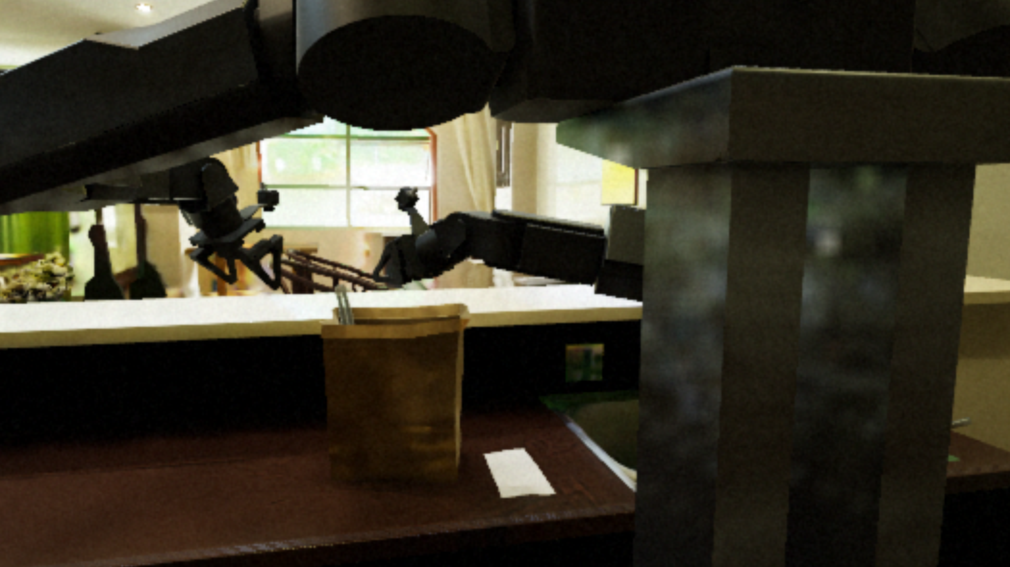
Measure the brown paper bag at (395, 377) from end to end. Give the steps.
True size ≈ 28.5 cm
Edges: (395, 307), (395, 482)
Size in pixels = 482 - 307 = 175 px
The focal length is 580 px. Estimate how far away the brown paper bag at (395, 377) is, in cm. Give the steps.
Distance from the camera = focal length · true size / size in pixels = 580 · 28.5 / 175 = 94.5 cm
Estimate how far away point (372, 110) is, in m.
0.38
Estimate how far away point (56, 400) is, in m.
1.15
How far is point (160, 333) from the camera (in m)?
1.03
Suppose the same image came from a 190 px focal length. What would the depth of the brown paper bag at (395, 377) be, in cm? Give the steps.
Distance from the camera = focal length · true size / size in pixels = 190 · 28.5 / 175 = 30.9 cm
